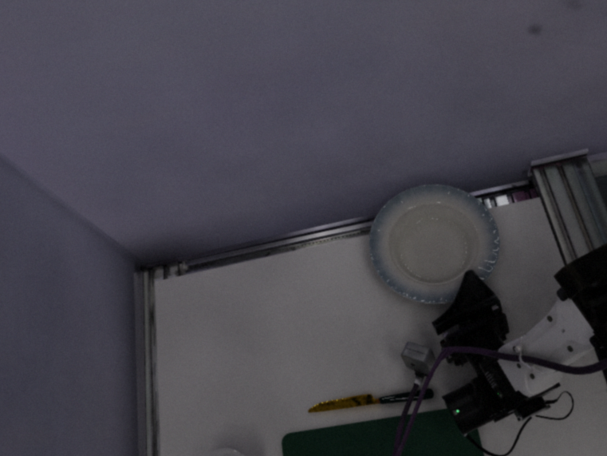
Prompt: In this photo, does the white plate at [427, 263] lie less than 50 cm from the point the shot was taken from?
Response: no

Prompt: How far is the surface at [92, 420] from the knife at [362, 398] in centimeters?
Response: approx. 40.9 cm

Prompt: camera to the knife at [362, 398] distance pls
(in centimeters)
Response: approx. 91.7 cm

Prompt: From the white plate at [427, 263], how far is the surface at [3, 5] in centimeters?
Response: approx. 70.3 cm

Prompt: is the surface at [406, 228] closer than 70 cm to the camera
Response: no

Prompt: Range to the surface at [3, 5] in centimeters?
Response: approx. 57.8 cm

